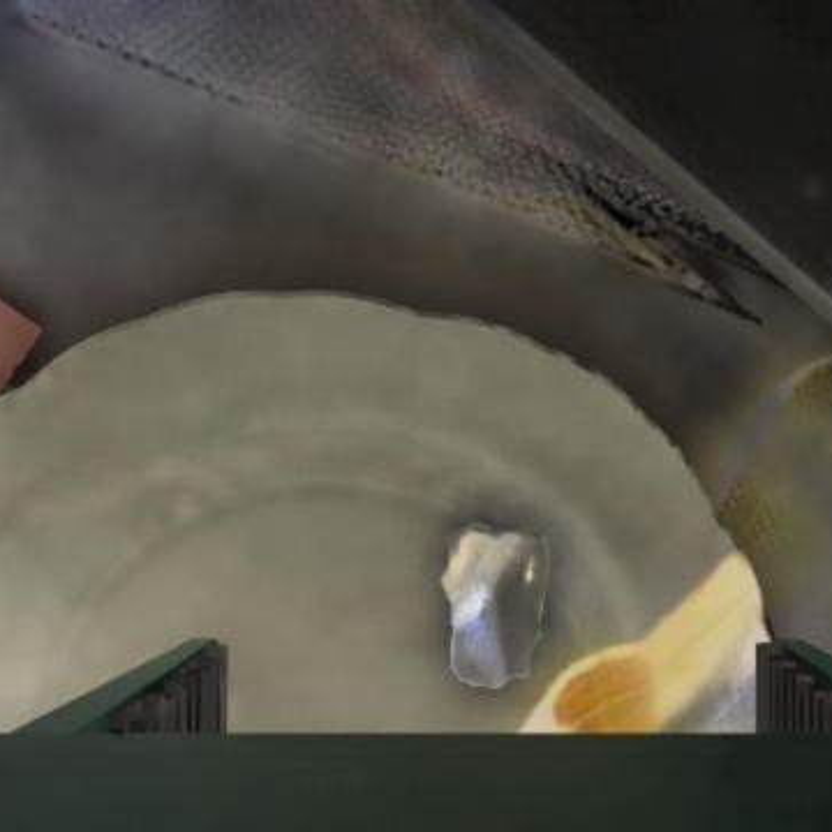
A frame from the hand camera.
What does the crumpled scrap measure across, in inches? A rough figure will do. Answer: 1 inch
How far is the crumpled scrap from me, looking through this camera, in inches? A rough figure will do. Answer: 10 inches
